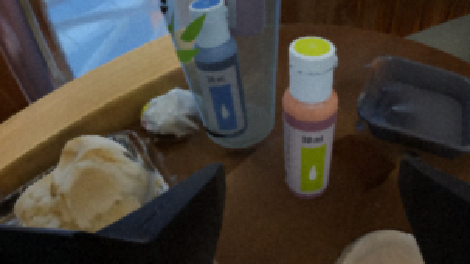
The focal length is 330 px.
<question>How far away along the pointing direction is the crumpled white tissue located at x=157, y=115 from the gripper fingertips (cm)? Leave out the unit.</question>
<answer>13</answer>
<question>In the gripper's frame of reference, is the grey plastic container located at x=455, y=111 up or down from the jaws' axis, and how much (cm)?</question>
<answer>down 3</answer>
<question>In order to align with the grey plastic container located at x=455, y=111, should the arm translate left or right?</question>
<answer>right</answer>
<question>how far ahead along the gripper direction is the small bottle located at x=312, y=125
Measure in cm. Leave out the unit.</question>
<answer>6</answer>
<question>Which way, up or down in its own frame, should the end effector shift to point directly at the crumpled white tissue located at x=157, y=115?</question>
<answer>down</answer>
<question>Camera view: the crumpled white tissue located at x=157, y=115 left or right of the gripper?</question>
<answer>left</answer>
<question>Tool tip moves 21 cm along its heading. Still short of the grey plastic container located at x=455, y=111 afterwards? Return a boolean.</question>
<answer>false</answer>
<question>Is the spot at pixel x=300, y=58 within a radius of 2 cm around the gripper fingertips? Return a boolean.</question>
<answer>false</answer>
